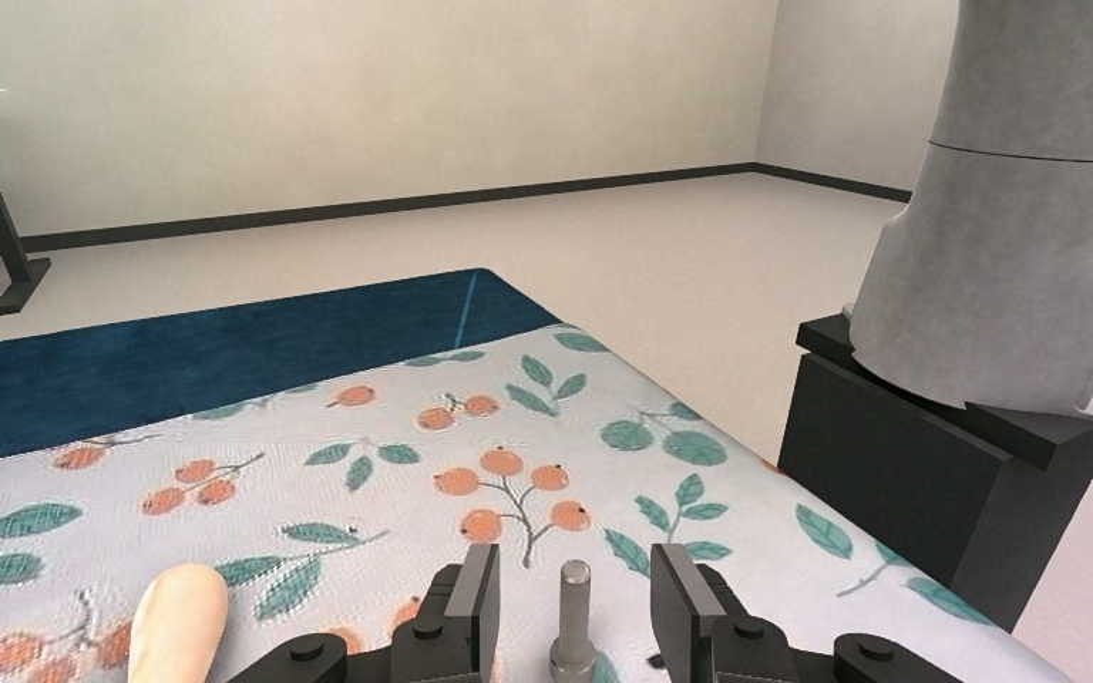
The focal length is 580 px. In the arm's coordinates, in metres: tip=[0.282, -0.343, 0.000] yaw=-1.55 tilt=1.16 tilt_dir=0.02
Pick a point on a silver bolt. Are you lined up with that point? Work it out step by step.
Silver bolt: pixel (574, 618)
Spot straight below the gripper: below the picture
Offset right in the picture ≈ 0.002 m
Offset up in the picture ≈ 0.031 m
Picture right, in the arm's axes = (cos(yaw), sin(yaw)) = (cos(-1.55), sin(-1.55)) = (0.021, -1.000)
Picture up, in the arm's axes = (-sin(yaw), cos(yaw)) = (1.000, 0.021)
Move = offset right × picture right + offset up × picture up = 0.002 × (0.021, -1.000) + 0.031 × (1.000, 0.021) = (0.031, -0.001) m
Target = tip + move = (0.282, -0.343) + (0.031, -0.001) = (0.313, -0.344) m
Distance to move = √(0.031² + (-0.001)²) = 0.031 m
Lined up (within 0.02 m)? 0.031 ≥ 0.02, so no
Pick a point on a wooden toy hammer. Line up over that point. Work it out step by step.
Wooden toy hammer: pixel (191, 606)
Spot straight below the gripper: below the picture
Offset right in the picture ≈ -0.128 m
Offset up in the picture ≈ 0.040 m
Picture right, in the arm's axes = (cos(yaw), sin(yaw)) = (cos(-1.55), sin(-1.55)) = (0.021, -1.000)
Picture up, in the arm's axes = (-sin(yaw), cos(yaw)) = (1.000, 0.021)
Move = offset right × picture right + offset up × picture up = -0.128 × (0.021, -1.000) + 0.040 × (1.000, 0.021) = (0.037, 0.129) m
Target = tip + move = (0.282, -0.343) + (0.037, 0.129) = (0.319, -0.214) m
Distance to move = √(0.037² + 0.129²) = 0.134 m
Lined up before moving (within 0.02 m)? 0.134 ≥ 0.02, so no
